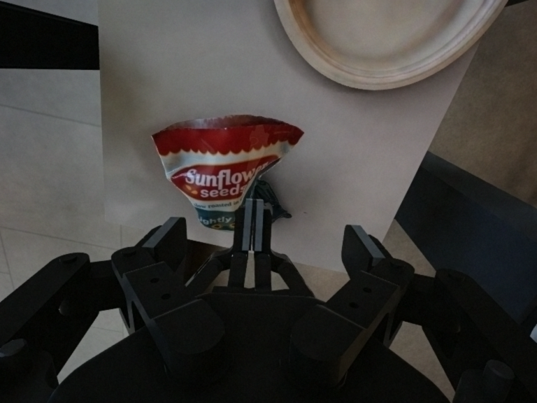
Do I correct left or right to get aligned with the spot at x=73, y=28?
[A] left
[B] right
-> A
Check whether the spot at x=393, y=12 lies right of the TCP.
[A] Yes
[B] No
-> A
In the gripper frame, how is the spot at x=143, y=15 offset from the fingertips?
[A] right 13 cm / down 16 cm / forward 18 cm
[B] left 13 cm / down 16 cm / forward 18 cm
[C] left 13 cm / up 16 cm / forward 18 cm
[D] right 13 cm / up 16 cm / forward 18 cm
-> C
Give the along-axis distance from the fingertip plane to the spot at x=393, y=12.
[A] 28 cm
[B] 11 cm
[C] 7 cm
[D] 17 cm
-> D
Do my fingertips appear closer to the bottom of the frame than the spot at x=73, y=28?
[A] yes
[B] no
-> A
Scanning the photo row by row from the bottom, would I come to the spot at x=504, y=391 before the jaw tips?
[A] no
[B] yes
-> B
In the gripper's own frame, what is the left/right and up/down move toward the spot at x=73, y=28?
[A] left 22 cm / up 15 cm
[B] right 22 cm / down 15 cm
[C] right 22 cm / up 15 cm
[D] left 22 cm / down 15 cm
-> A
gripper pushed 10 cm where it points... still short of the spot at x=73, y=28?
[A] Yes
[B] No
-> A
